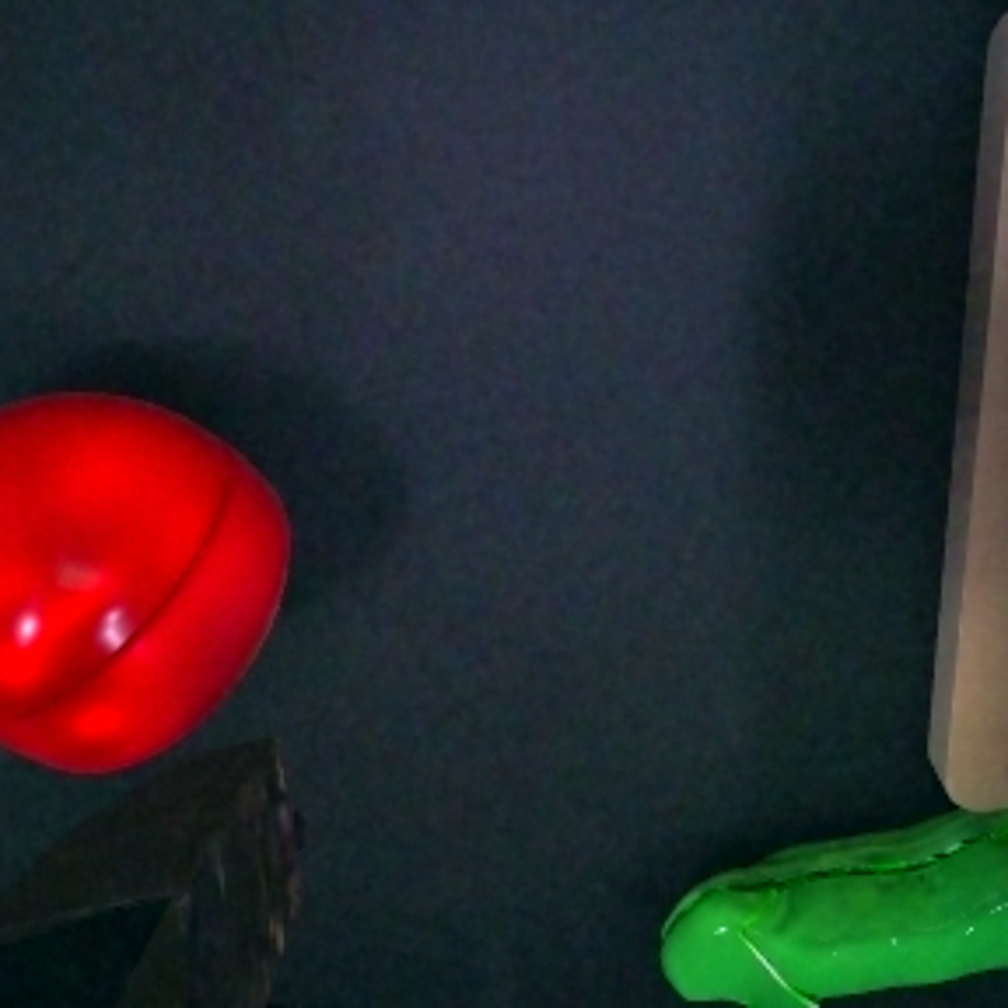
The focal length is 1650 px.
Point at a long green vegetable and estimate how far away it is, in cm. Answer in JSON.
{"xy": [778, 957], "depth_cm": 30.0}
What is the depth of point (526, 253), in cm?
25.5
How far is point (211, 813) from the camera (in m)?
0.114
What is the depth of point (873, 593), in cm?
29.5
